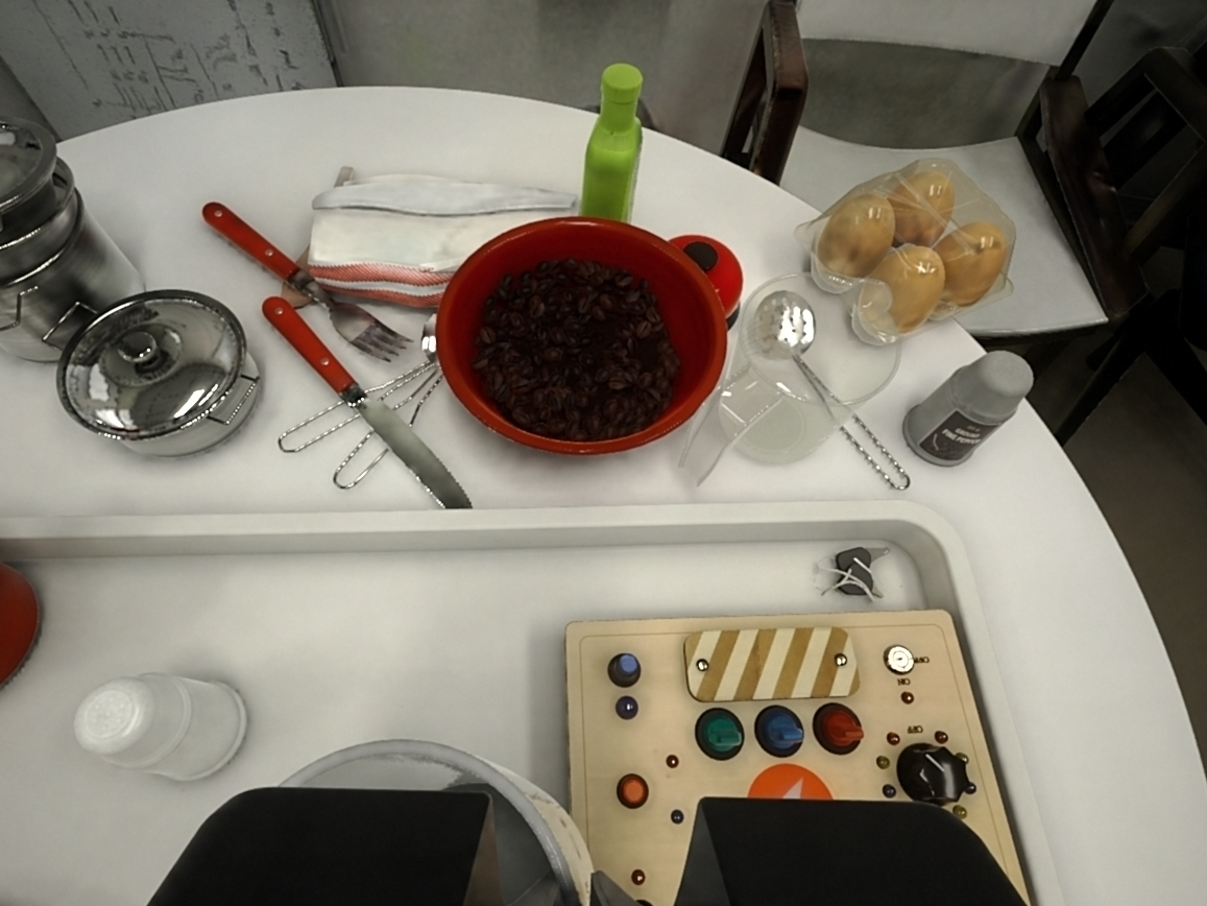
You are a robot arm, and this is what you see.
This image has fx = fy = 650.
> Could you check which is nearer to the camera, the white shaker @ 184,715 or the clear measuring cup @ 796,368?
The white shaker.
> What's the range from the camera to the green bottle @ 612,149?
376 mm.
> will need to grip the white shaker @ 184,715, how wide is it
40 mm.
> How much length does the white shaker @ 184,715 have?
76 mm.
